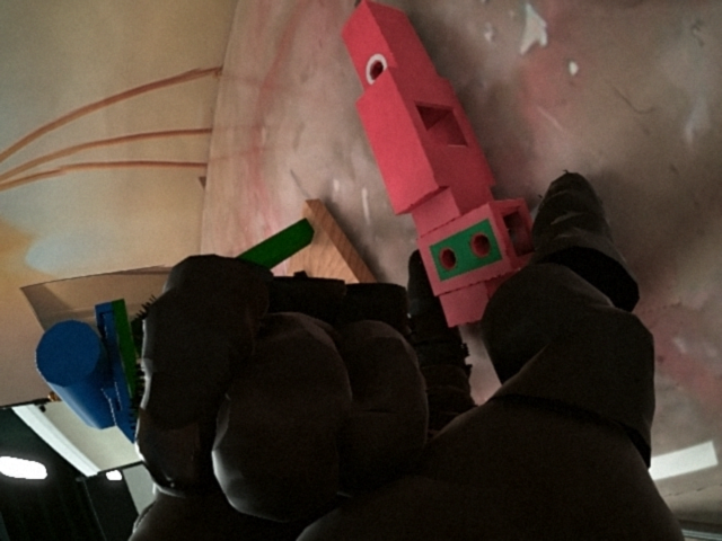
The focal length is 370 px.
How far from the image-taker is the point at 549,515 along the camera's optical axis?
0.078ft

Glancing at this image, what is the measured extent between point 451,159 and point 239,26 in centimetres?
30.9

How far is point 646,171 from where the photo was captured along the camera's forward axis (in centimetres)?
7.5

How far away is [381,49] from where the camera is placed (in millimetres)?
114

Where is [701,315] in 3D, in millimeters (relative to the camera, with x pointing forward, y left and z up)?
(68, -91, -12)

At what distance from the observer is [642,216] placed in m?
0.079

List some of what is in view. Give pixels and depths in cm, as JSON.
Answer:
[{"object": "headstock", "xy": [438, 134], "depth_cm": 12.7}, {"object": "bearing", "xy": [77, 382], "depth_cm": 9.0}]

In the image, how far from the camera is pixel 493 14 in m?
0.100

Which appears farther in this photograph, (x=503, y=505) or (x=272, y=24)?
(x=272, y=24)

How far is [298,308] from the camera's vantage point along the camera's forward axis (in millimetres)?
72

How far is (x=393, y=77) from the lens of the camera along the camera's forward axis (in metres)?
0.106

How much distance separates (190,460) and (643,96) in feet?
0.404

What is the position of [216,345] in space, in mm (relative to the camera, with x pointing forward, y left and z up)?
(47, 20, -10)

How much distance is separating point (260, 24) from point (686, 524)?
1.279 feet

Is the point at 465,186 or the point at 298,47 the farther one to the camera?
the point at 298,47

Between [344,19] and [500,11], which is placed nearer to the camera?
[500,11]

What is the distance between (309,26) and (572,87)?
0.172 m

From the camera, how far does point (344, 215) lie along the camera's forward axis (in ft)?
0.662
